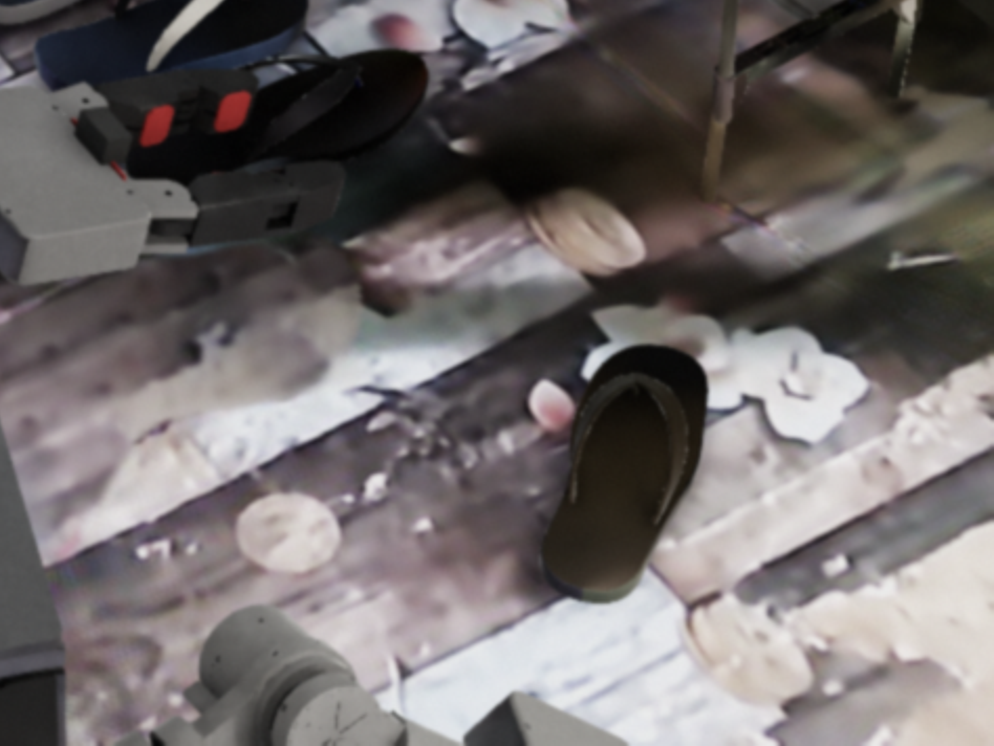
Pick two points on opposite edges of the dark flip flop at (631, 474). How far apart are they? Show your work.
Actual size ≈ 9.3 cm
Edges: (568, 459), (689, 489)
Apparent size = √((689 - 568)² + (489 - 459)²) = 125 px
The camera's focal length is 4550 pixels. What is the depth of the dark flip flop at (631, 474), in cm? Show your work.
Depth = focal length · actual size / apparent size = 4550 · 9.3 / 125 = 338.5 cm
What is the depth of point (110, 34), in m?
3.616
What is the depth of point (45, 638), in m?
2.689
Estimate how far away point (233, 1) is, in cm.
364.7
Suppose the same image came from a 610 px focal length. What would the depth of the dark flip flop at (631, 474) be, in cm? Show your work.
Depth = focal length · actual size / apparent size = 610 · 9.3 / 125 = 45.4 cm
